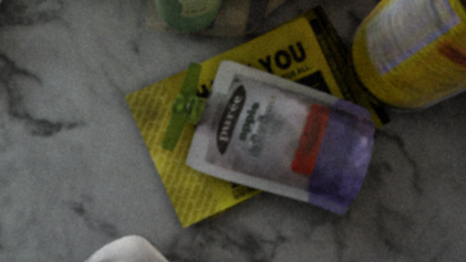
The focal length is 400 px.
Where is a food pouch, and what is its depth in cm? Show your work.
Position in the image: (244, 140)
Endpoints: (203, 112), (367, 166)
Apparent size = √((367 - 203)² + (166 - 112)²) = 173 px
Physical size ≈ 11.1 cm
Depth = focal length × physical size / apparent size = 400 × 11.1 / 173 = 25.7 cm
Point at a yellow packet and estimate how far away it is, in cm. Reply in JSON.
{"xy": [333, 34], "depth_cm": 29.9}
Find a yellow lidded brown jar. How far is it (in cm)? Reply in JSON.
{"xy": [458, 23], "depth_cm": 18.8}
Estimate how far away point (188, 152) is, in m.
0.282
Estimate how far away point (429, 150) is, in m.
0.292
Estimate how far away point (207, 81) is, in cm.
28.8
